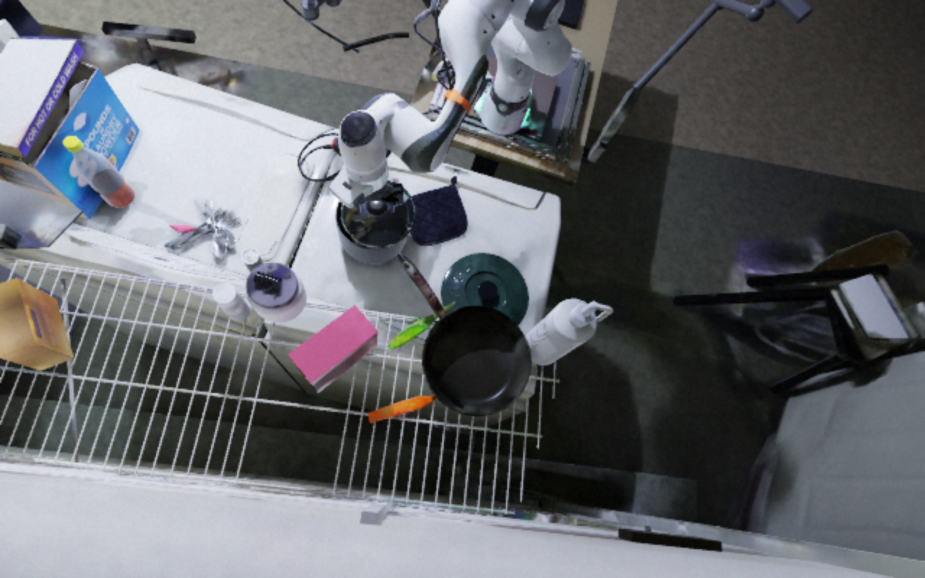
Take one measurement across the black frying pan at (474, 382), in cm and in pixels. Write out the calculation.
Physical size ~ 17.3 cm
Edge pixels: (426, 338), (512, 319)
Size in the image = sqrt((512 - 426)**2 + (338 - 319)**2) = 88 px
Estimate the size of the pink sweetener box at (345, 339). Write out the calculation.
Physical size ~ 14.1 cm
Edge pixels: (303, 374), (369, 320)
Size in the image = sqrt((369 - 303)**2 + (374 - 320)**2) = 85 px
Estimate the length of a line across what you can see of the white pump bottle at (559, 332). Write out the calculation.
Physical size ~ 7.4 cm
Edge pixels: (546, 316), (573, 349)
Size in the image = sqrt((573 - 546)**2 + (349 - 316)**2) = 43 px
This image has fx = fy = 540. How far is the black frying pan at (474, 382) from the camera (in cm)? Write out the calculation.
Depth = focal length * physical size / size in the image = 540 * 17.3 / 88 = 106.2 cm
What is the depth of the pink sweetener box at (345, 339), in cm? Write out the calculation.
Depth = focal length * physical size / size in the image = 540 * 14.1 / 85 = 89.6 cm
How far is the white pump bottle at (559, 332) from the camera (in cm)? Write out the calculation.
Depth = focal length * physical size / size in the image = 540 * 7.4 / 43 = 92.9 cm
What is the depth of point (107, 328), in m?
2.175
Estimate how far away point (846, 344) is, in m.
2.006
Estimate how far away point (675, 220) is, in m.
2.755
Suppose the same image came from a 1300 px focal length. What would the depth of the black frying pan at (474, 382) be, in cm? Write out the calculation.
Depth = focal length * physical size / size in the image = 1300 * 17.3 / 88 = 255.6 cm
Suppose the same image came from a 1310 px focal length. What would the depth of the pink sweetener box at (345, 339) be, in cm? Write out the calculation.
Depth = focal length * physical size / size in the image = 1310 * 14.1 / 85 = 217.3 cm
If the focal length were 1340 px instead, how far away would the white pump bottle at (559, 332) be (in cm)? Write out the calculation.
Depth = focal length * physical size / size in the image = 1340 * 7.4 / 43 = 230.6 cm
